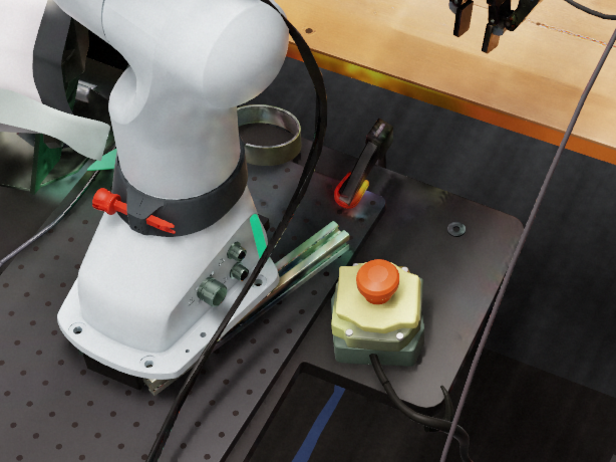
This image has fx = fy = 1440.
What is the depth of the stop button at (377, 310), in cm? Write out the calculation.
True size ~ 9.3 cm
Edges: (377, 259), (377, 355)
Size in pixels = 355 - 259 = 96 px
Distance from the camera = focal length * true size / size in pixels = 1440 * 9.3 / 96 = 139.5 cm
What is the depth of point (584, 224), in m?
2.565
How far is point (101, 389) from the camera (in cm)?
136.2
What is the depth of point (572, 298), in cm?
246.3
